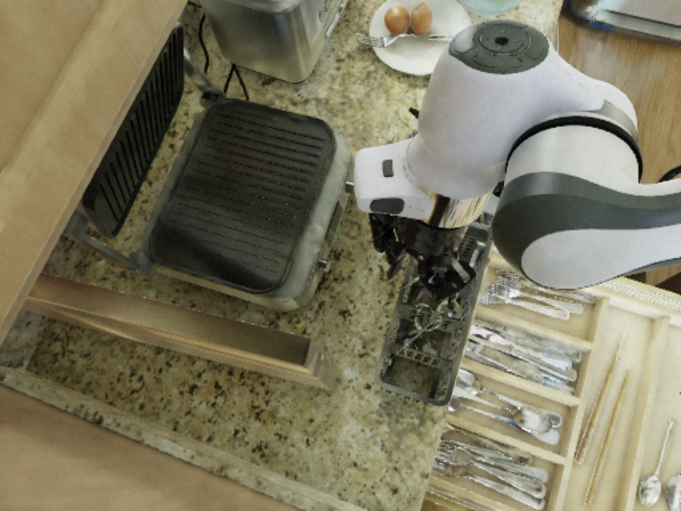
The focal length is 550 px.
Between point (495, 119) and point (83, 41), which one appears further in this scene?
point (495, 119)

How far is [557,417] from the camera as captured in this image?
0.89 metres

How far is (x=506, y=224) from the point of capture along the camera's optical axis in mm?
390

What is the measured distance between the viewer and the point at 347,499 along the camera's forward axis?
766 millimetres

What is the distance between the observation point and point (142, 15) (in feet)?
1.28

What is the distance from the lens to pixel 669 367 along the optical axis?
0.90 meters

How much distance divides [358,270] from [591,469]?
1.580 feet

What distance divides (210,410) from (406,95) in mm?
618

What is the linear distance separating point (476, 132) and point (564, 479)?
64.2cm

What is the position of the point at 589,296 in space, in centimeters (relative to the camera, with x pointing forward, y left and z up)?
(93.4, -42.6, -6.9)

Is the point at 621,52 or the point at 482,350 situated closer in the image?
the point at 482,350

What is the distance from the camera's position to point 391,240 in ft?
2.17

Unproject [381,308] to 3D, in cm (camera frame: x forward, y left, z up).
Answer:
(84.7, -6.3, -8.1)

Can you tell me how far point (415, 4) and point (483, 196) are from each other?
0.66m

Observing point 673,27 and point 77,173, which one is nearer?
point 77,173

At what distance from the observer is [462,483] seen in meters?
0.87

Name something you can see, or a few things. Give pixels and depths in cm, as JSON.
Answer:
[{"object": "brown egg", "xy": [419, 12], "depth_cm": 96.2}, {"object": "silver fork", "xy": [488, 454], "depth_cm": 86.9}, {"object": "black kitchen appliance", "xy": [250, 168], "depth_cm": 83.7}, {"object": "wooden drawer", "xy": [596, 324], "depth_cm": 90.3}, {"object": "silver spoon", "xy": [526, 414], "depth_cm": 87.6}, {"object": "brown wooden box", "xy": [149, 321], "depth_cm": 52.8}]

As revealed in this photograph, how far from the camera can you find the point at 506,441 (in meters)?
0.85
